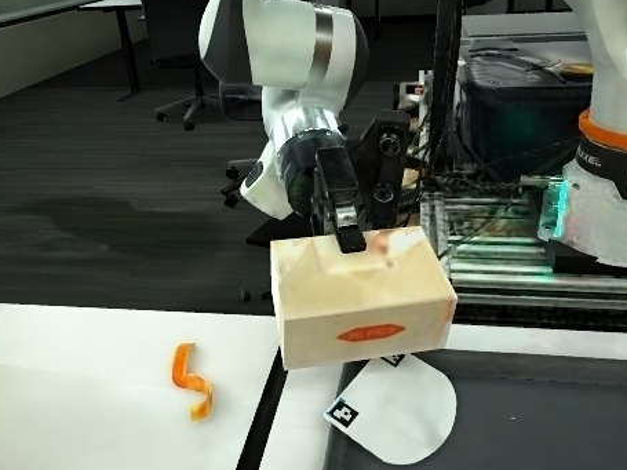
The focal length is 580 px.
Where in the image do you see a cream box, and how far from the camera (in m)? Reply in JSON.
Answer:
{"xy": [400, 313], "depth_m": 0.443}

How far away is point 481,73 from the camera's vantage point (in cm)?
93.9

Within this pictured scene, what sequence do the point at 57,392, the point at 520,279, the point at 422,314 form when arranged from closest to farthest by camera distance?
the point at 422,314 → the point at 57,392 → the point at 520,279

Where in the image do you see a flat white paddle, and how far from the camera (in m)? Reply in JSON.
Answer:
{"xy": [394, 394], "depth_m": 0.518}

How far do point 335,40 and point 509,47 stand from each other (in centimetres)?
61.6

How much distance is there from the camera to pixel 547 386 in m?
0.542

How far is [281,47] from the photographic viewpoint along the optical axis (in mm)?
591

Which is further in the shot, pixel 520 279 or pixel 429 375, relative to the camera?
pixel 520 279

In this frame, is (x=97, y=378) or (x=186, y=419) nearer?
(x=186, y=419)

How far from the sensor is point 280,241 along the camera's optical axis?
0.489 m

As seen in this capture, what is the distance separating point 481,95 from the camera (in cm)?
85.0

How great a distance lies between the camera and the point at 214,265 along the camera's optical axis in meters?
2.291

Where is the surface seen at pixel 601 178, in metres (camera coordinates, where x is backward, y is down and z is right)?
(-0.681, -0.067, 0.341)

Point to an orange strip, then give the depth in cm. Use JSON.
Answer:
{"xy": [200, 383], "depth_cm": 57.9}

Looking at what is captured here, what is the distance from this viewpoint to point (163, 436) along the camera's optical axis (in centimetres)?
53.2

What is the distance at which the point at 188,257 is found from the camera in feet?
7.753

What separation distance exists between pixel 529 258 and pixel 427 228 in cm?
14.8

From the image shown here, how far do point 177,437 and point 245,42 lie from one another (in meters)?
0.387

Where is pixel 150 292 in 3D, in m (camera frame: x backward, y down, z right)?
(-2.140, 0.214, -0.602)

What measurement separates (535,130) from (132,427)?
27.32 inches
